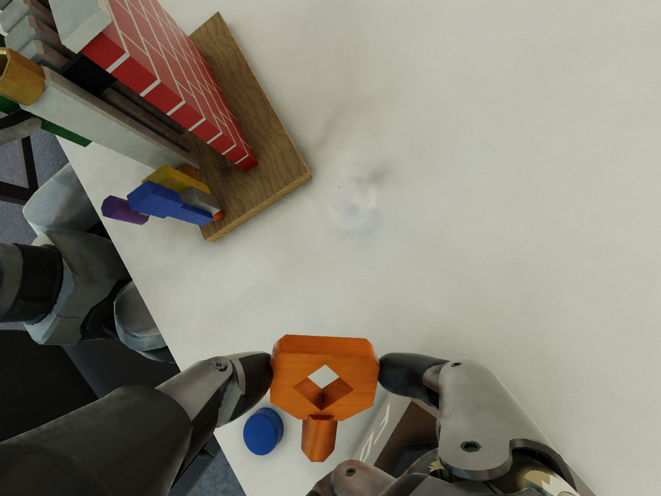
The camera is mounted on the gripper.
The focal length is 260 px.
Which is closer to where the photo was taken from, pixel (610, 191) or the key at pixel (297, 352)?
key at pixel (297, 352)
how far is it the wall at pixel (189, 90) to the key at pixel (297, 352)
[inches] Round it.
7
Quick one: the wall at pixel (189, 90) nearer the lens than pixel (223, 325)?
Yes.
how far apart pixel (533, 92) and pixel (282, 260)
[inches] Round it.
9
